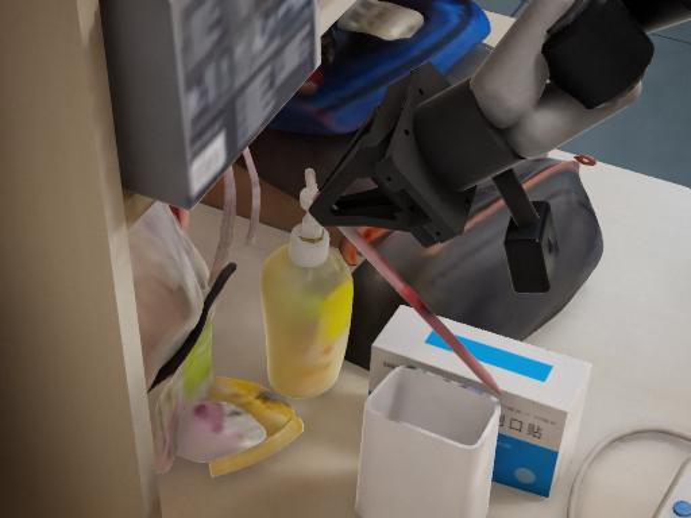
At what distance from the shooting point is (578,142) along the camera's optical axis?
9.067ft

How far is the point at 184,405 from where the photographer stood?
3.800 feet

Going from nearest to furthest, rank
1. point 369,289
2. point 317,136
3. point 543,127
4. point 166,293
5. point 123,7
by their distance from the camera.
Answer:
point 123,7
point 543,127
point 166,293
point 369,289
point 317,136

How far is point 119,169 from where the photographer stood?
0.892 m

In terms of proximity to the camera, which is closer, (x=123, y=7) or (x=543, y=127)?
(x=123, y=7)

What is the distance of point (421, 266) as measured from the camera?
1.179 meters

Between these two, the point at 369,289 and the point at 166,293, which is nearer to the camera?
the point at 166,293

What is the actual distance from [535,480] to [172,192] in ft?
1.294

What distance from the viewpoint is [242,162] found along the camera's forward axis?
1326mm

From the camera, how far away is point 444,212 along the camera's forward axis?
89.1 cm

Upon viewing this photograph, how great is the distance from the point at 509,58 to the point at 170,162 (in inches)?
7.67

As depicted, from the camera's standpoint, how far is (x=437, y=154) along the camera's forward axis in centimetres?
88.9

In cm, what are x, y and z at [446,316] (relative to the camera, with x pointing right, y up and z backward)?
(7.7, -4.4, -120.1)

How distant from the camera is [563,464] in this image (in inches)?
44.96

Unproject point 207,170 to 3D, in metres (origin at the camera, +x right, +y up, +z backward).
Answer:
(-0.078, 0.050, -0.891)

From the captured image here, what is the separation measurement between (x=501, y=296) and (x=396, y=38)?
253mm

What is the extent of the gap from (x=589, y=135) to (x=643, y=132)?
0.097 metres
